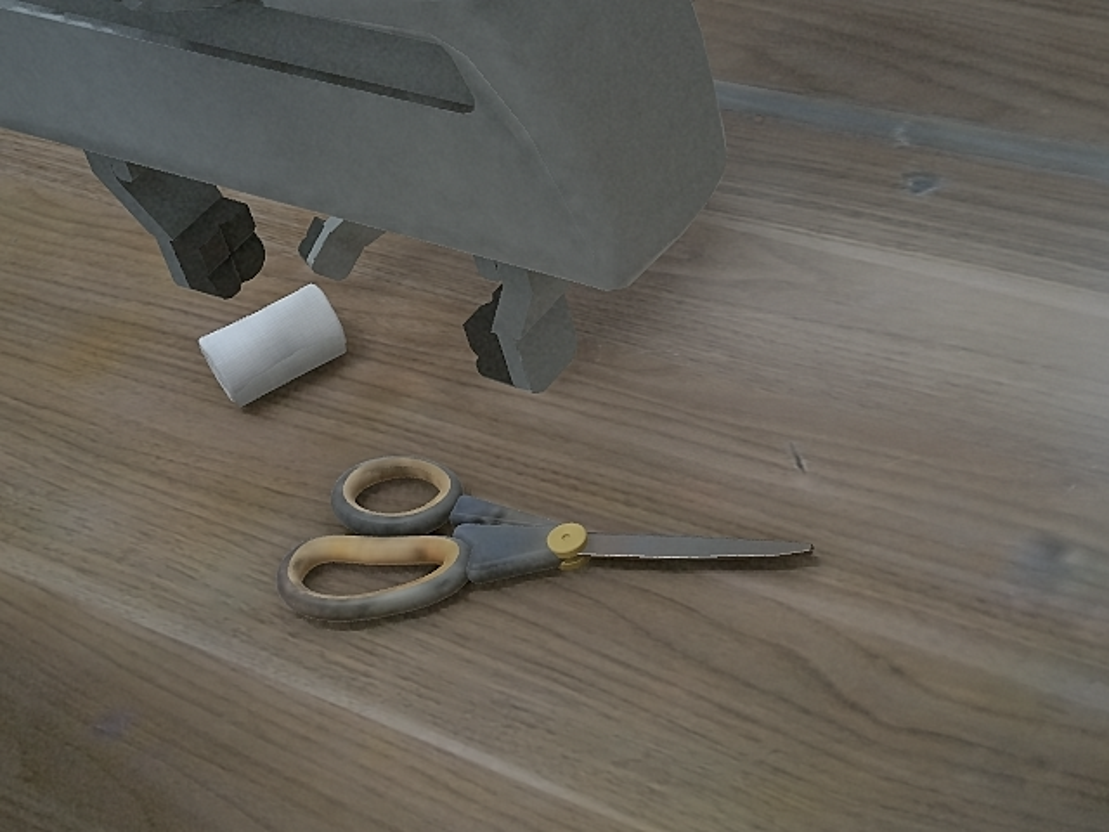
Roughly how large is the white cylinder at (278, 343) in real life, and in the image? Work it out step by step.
Actual size ≈ 5.5 cm
Opposite edges: (215, 375), (336, 315)
Size in the image = sqrt((336 - 215)^2 + (375 - 315)^2) = 135 px
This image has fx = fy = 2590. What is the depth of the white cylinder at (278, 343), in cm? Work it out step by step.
Depth = focal length * actual size / size in the image = 2590 * 5.5 / 135 = 105.5 cm
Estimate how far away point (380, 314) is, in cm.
109.1
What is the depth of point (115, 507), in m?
1.037
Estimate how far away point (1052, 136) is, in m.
1.071
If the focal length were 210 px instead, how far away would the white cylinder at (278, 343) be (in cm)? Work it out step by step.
Depth = focal length * actual size / size in the image = 210 * 5.5 / 135 = 8.6 cm
